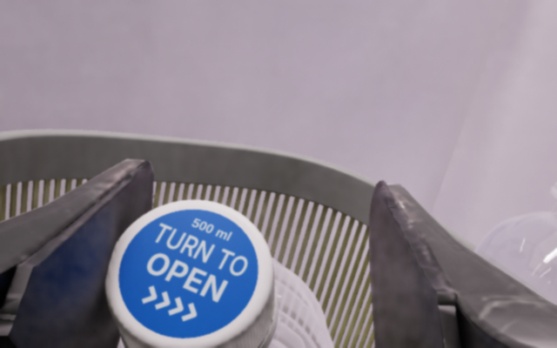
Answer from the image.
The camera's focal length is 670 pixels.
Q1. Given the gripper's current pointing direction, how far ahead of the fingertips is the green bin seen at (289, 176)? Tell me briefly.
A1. About 146 mm, forward only.

